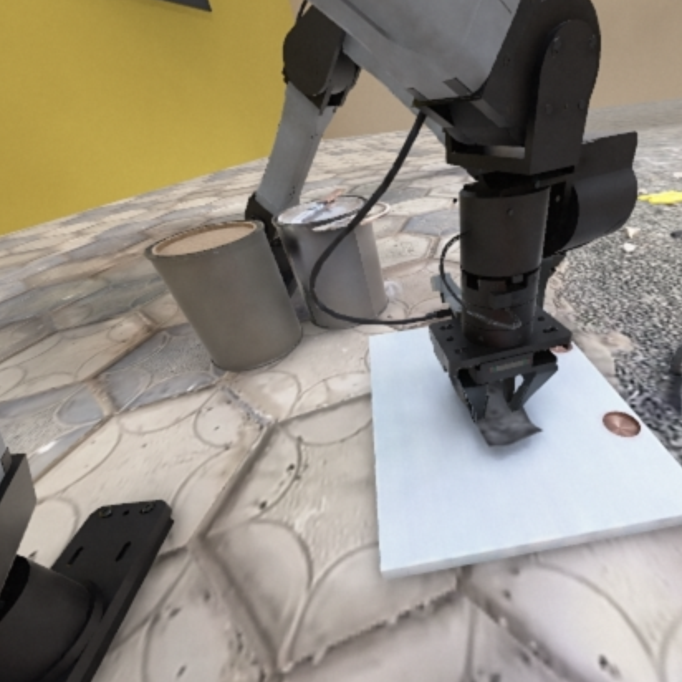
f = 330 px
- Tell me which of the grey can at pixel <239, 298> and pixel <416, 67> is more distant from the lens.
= grey can at pixel <239, 298>
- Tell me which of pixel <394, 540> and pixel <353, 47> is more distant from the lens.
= pixel <353, 47>
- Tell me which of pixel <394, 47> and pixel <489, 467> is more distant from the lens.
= pixel <489, 467>
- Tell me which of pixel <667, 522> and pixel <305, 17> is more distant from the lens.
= pixel <305, 17>
